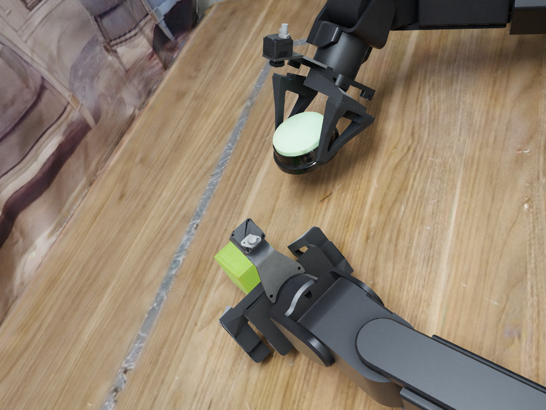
Question: The spot at pixel [133, 53] is how far from the camera? Measure in inches. Leave out the unit.
Answer: 44.0

Question: The spot at pixel [43, 82] is how far from the camera? Measure in inches. Leave out the unit.
Answer: 34.5

Question: The spot at pixel [117, 89] is how far from the camera? Measure in inches. Leave out the unit.
Answer: 43.0

Question: The spot at pixel [186, 260] is how far from the camera? Measure in inches. Leave out the unit.
Answer: 30.7

Question: The spot at pixel [369, 25] is how far from the camera? Measure in inches. Leave out the unit.
Answer: 25.5

